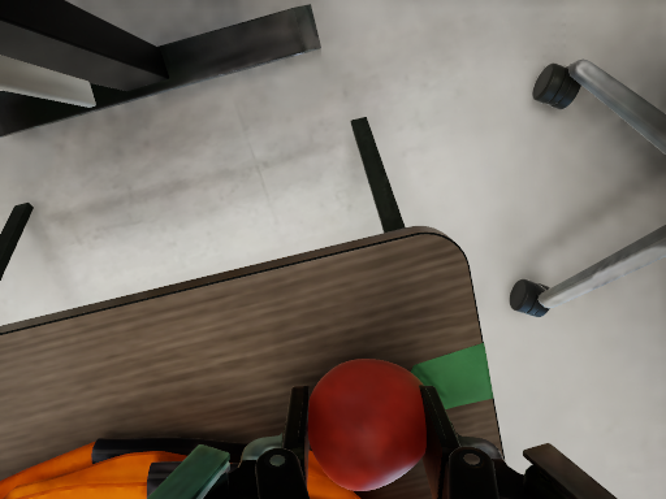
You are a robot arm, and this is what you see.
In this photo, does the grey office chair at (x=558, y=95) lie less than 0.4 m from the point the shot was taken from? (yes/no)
no

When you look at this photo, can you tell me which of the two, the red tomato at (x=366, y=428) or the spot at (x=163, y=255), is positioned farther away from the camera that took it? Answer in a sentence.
Between the red tomato at (x=366, y=428) and the spot at (x=163, y=255), the more distant from the lens is the spot at (x=163, y=255).

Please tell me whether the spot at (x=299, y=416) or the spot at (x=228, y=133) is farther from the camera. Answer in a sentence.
Ranking the spot at (x=299, y=416) and the spot at (x=228, y=133) by depth, the farther comes out as the spot at (x=228, y=133).

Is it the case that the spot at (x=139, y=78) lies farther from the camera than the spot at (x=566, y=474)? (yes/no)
yes

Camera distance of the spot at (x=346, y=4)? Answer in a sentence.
The estimated depth of the spot at (x=346, y=4) from the camera is 0.769 m.

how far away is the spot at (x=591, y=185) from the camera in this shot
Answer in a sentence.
The camera is separated from the spot at (x=591, y=185) by 0.838 m.

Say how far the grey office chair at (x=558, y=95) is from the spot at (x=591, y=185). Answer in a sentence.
The spot at (x=591, y=185) lies at a distance from the grey office chair at (x=558, y=95) of about 0.196 m.

